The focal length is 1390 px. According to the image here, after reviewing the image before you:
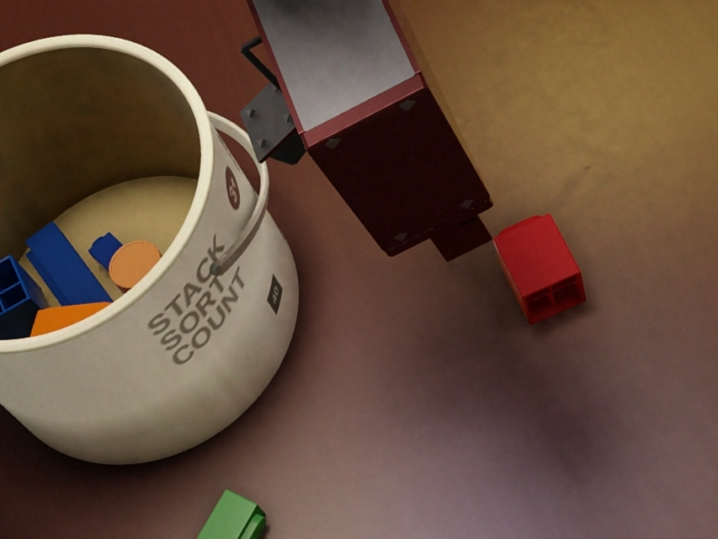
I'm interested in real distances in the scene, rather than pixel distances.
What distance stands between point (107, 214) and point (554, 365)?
26.7 centimetres

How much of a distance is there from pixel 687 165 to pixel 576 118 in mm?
68

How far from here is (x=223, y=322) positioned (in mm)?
663

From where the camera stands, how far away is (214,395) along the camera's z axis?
691 mm

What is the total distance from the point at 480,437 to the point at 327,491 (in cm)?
8.0

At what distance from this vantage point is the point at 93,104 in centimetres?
72.8

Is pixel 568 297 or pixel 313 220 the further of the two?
pixel 313 220

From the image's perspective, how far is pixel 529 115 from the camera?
768 mm

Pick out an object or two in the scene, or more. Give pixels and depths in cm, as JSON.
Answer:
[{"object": "red toy brick", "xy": [533, 250], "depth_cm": 69.0}]

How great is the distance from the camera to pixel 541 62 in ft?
2.570

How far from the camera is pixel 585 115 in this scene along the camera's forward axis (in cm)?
76.0

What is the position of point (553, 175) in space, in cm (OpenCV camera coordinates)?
(10.4, -5.0, 74.6)

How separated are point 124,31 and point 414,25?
0.611ft

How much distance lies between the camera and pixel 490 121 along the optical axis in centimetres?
77.2

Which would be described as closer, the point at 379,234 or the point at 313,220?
the point at 379,234

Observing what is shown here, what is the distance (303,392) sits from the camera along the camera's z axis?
28.26 inches

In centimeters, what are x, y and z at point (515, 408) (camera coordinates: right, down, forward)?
(7.7, 6.8, 68.6)

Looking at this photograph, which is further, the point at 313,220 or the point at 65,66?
the point at 313,220
